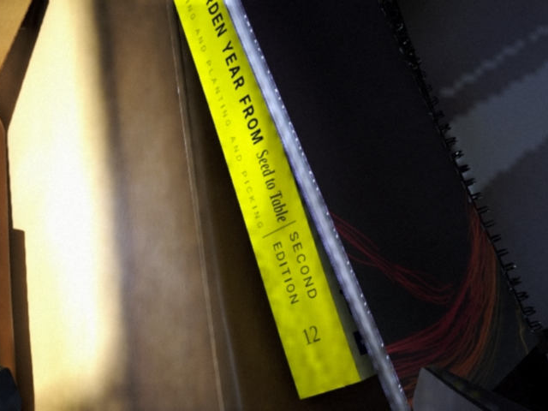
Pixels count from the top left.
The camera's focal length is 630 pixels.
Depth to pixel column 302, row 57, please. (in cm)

27.6

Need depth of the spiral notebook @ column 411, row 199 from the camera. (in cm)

29.9

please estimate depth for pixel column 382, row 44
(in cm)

34.9

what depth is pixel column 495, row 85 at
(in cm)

162.0

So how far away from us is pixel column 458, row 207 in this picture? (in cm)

33.6

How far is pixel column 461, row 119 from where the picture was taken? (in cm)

169.4

